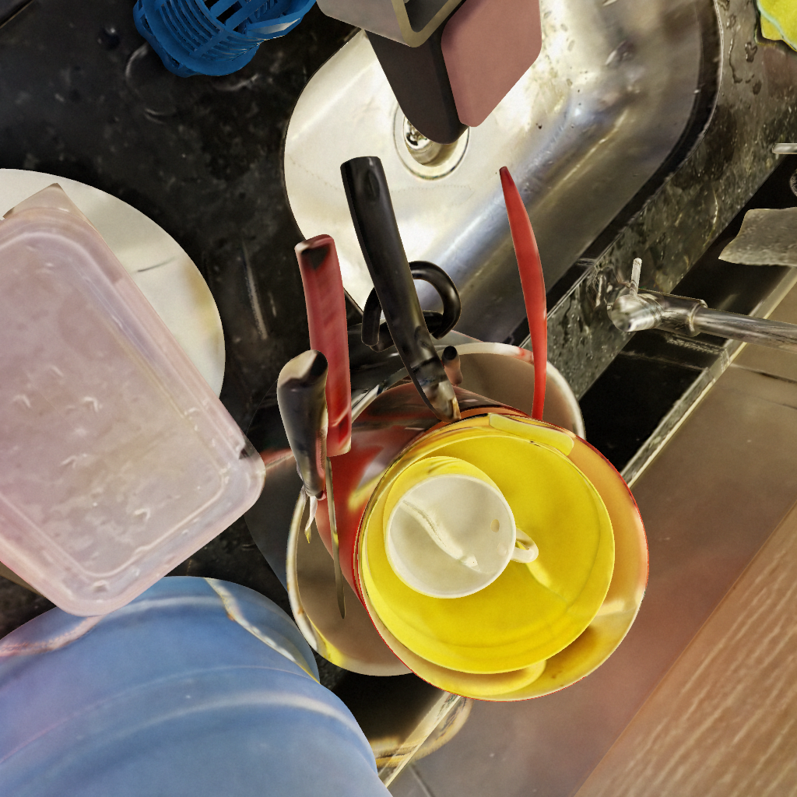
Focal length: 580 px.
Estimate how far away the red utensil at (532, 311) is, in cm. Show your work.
Actual size ≈ 14.5 cm
Endpoints: (516, 186), (544, 398)
Apparent size = √((544 - 516)² + (398 - 186)²) = 214 px
Distance = focal length × actual size / apparent size = 580 × 14.5 / 214 = 39.3 cm
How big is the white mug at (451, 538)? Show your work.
Actual size ≈ 9.0 cm
Endpoints: (406, 469), (484, 587)
Apparent size = √((484 - 406)² + (587 - 469)²) = 141 px
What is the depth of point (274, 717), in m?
0.333
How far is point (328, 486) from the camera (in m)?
0.352
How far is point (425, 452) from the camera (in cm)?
34.6
